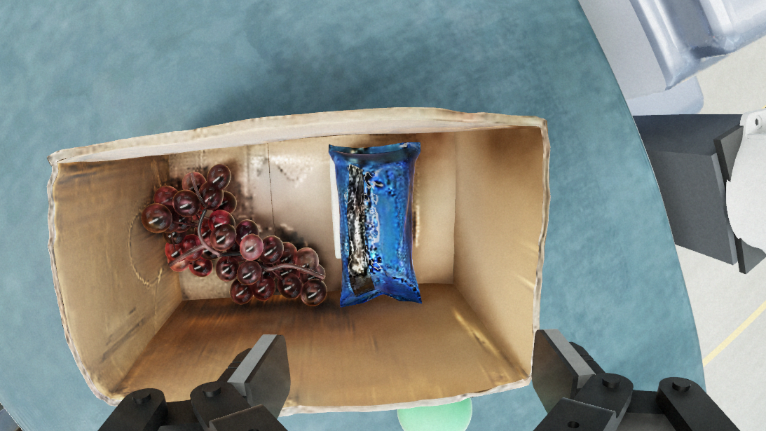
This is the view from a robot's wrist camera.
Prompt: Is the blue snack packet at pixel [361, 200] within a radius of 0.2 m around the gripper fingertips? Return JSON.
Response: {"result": true}

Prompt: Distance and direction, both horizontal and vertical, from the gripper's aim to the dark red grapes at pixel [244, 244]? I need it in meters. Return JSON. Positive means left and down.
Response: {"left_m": 0.108, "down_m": -0.015}

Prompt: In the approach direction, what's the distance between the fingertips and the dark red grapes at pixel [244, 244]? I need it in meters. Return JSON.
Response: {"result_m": 0.134}

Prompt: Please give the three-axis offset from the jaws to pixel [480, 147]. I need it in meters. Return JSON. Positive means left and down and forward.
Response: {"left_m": -0.046, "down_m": -0.074, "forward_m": 0.139}

